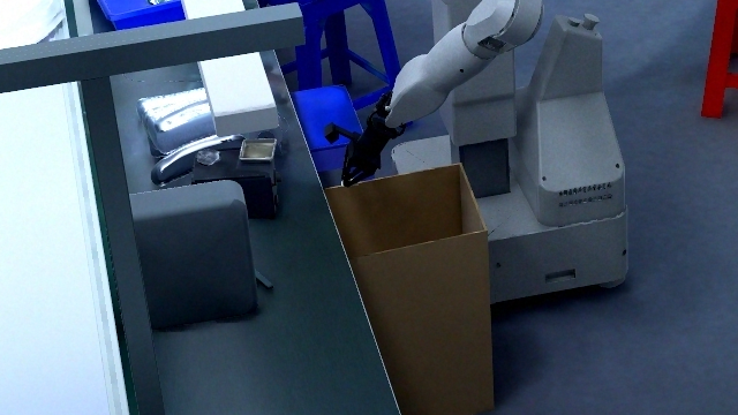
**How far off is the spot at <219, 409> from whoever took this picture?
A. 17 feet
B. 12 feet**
B. 12 feet

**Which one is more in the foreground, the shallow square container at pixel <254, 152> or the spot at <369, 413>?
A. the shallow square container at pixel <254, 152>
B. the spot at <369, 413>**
B. the spot at <369, 413>

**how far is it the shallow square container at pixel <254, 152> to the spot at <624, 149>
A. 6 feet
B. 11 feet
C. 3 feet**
A. 6 feet

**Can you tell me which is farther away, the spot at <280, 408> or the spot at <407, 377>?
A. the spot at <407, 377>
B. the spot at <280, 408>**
A. the spot at <407, 377>

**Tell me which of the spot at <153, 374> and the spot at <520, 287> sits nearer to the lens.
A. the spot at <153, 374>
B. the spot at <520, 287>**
A. the spot at <153, 374>

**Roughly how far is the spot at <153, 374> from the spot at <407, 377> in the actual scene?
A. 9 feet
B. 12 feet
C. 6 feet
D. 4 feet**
C. 6 feet

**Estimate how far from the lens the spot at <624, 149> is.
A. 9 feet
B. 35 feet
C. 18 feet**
C. 18 feet

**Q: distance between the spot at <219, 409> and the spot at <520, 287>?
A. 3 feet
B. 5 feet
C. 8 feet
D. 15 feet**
B. 5 feet

